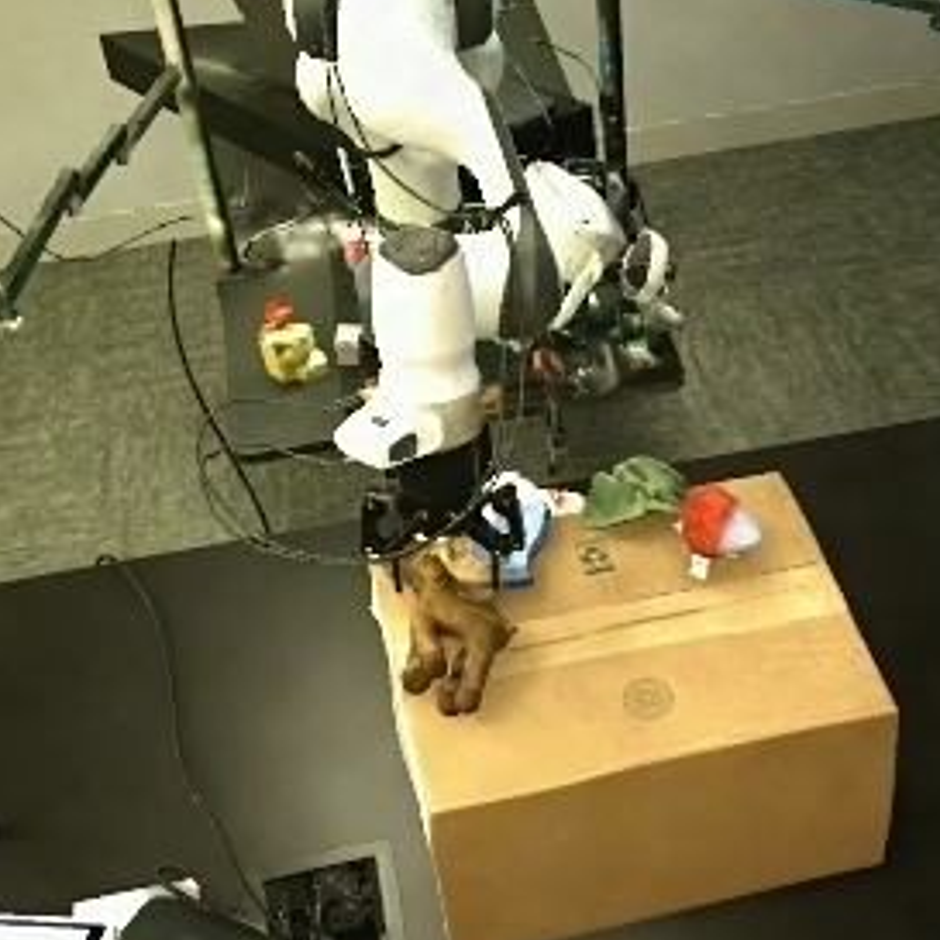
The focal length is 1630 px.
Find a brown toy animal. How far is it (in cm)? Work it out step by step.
Position in the image: (456, 569)
Opposite edges: (410, 625), (516, 628)
Apparent size = sqrt((516 - 410)^2 + (628 - 625)^2) = 106 px
Actual size ≈ 10.4 cm
Depth = focal length * actual size / apparent size = 1630 * 10.4 / 106 = 159.9 cm
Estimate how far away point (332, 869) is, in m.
1.78
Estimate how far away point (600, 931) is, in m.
1.69
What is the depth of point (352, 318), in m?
2.31
